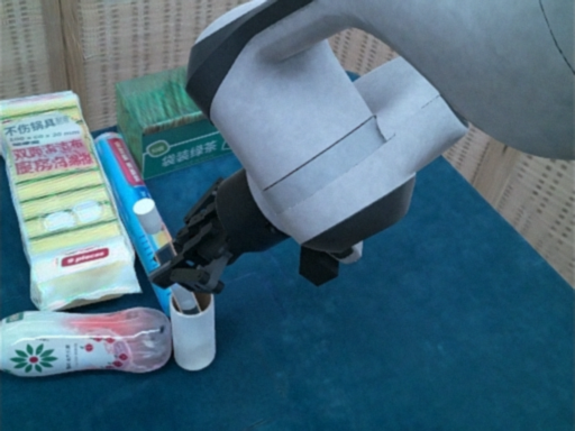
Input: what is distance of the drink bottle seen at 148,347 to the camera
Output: 0.770 m or so.
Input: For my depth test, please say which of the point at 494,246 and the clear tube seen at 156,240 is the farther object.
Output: The farther one is the point at 494,246.
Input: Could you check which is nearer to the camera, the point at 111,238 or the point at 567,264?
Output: Should be the point at 111,238.
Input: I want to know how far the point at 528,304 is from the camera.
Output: About 0.953 m.
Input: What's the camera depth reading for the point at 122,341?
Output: Maybe 0.767 m.
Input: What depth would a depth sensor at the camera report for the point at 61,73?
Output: Roughly 1.405 m.
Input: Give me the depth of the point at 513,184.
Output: About 1.444 m from the camera.
